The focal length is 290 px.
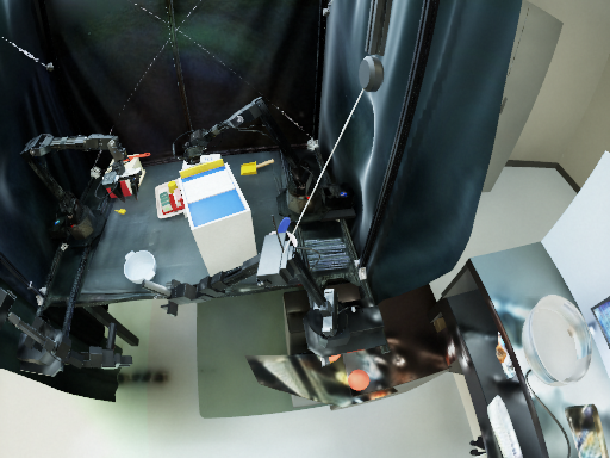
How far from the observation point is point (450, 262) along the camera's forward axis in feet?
1.986

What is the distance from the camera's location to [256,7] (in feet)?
2.833

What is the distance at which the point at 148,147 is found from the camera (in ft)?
4.035

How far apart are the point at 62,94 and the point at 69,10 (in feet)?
1.277

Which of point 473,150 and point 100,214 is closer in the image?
point 473,150

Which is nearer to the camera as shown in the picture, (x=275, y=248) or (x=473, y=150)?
(x=473, y=150)

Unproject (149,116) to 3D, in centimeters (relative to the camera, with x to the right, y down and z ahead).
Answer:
(-71.1, -51.5, 111.2)

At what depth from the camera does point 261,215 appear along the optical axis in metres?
1.089

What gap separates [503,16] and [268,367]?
3.488 ft

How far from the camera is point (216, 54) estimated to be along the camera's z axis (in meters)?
0.979

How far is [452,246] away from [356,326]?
0.336m

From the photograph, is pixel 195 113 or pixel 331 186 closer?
pixel 331 186

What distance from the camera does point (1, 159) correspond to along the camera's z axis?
59.1 cm

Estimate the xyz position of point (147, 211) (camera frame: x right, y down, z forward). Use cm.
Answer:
(-66.3, -7.3, 108.1)

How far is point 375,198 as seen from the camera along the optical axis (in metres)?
0.752

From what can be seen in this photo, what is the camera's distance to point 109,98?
985mm

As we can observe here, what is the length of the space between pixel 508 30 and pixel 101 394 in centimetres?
191.1
